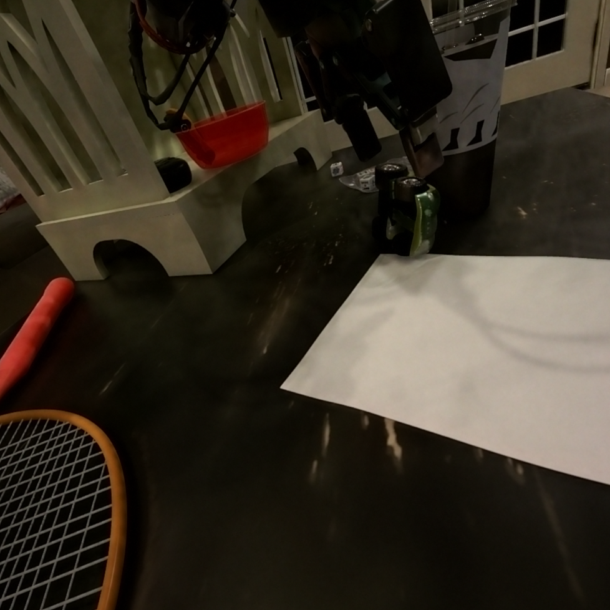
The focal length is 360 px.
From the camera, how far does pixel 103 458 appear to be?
22.4cm

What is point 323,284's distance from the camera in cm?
31.9

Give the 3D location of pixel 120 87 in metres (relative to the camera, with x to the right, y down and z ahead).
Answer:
(-0.296, -0.349, 0.585)

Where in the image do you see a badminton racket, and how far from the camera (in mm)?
(35, 333), 361 mm

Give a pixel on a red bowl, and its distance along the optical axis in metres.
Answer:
(246, 131), 0.415 metres

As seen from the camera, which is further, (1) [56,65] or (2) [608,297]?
(1) [56,65]

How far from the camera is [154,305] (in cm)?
38.4

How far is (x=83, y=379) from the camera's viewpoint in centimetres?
30.5

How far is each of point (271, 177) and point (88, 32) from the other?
1.116 ft

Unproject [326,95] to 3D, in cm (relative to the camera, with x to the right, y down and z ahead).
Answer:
(1.7, -16.4, 28.5)

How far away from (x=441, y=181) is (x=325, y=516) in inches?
11.38

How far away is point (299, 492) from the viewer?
16.9 centimetres

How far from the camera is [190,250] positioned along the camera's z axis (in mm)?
396

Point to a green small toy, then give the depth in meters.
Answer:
(398, 186), 0.283 meters

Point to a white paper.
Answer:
(416, 320)

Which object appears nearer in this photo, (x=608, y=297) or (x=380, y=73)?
(x=608, y=297)

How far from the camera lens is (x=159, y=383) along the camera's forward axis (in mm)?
270

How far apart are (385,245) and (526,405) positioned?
0.206 meters

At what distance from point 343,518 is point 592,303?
18.5cm

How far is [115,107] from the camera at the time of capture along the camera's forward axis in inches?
13.06

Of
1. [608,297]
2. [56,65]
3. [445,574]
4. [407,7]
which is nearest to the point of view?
[445,574]
